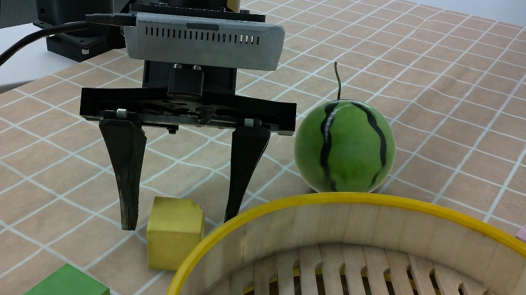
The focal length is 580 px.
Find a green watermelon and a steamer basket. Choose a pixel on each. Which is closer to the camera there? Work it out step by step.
Green watermelon: pixel (353, 131), depth ~ 41.2 cm
Steamer basket: pixel (216, 270), depth ~ 33.3 cm
Depths: 33.3 < 41.2
Closer to the camera: steamer basket
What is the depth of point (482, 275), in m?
0.346
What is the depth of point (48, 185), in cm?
46.1
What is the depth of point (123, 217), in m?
0.377
